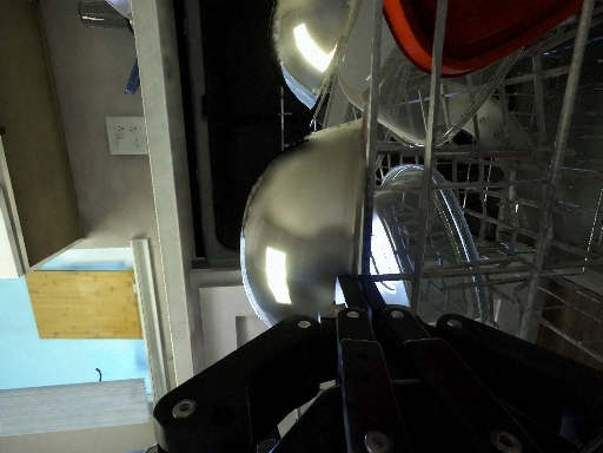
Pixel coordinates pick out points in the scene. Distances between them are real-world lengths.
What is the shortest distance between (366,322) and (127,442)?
1845mm

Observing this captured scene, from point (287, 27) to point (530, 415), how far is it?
394 mm

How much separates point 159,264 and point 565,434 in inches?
53.70

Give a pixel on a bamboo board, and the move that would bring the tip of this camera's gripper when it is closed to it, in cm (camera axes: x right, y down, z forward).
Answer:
[99,303], offset (-82.6, 27.3, 117.6)

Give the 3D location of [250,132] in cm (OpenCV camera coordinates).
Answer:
(-17.9, -32.7, 118.5)

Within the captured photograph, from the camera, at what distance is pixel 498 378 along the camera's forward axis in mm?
113

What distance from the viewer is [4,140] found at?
88.1 cm

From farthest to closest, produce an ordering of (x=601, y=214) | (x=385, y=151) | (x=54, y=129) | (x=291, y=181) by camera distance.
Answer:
(x=54, y=129) > (x=601, y=214) > (x=385, y=151) > (x=291, y=181)

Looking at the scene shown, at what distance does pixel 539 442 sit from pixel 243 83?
1214 millimetres

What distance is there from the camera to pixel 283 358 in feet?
0.342

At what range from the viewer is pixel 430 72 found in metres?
0.200

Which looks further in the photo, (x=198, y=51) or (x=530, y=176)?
(x=198, y=51)

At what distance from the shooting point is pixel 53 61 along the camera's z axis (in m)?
1.082

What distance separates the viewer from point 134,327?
54.10 inches

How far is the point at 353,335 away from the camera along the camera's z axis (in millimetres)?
109

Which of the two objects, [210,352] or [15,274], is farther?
[15,274]

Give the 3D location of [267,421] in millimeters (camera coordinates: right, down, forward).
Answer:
(-10, 59, 103)

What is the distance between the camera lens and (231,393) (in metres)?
0.086
